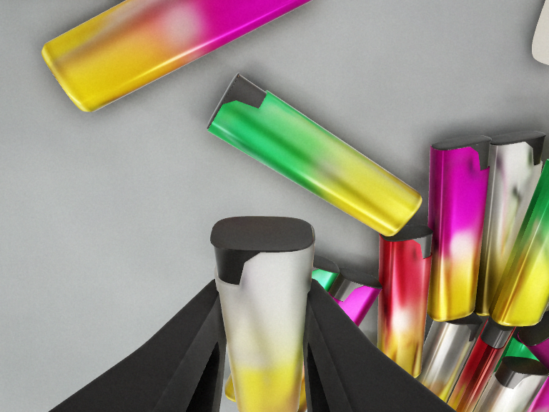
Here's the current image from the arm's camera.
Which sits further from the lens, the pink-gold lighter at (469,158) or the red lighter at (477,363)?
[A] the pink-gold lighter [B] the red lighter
[B] the red lighter
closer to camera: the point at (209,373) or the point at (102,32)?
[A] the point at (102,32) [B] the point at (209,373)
[B] the point at (209,373)
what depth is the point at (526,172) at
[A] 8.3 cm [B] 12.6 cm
[B] 12.6 cm
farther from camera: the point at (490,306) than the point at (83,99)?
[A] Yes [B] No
[A] Yes
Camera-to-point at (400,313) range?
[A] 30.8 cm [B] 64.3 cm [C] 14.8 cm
[C] 14.8 cm
